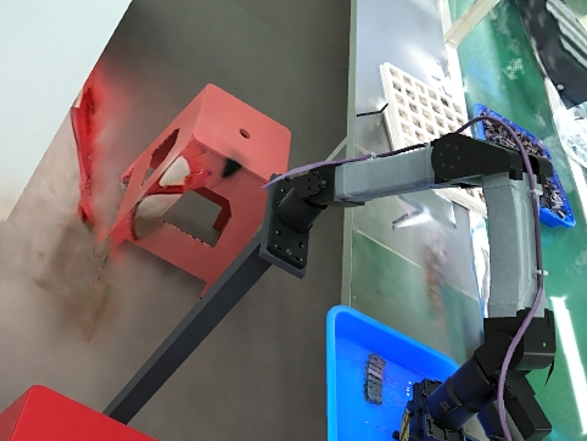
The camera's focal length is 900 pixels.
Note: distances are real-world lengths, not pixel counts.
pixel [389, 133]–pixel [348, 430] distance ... 2.8 ft
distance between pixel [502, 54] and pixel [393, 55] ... 2.1 ft
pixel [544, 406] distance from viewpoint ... 5.3 ft
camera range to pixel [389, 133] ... 6.4 ft
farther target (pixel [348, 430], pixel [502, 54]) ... pixel [502, 54]
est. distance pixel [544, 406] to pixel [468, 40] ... 4.4 ft
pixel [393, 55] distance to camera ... 7.4 ft
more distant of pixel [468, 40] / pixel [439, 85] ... pixel [468, 40]
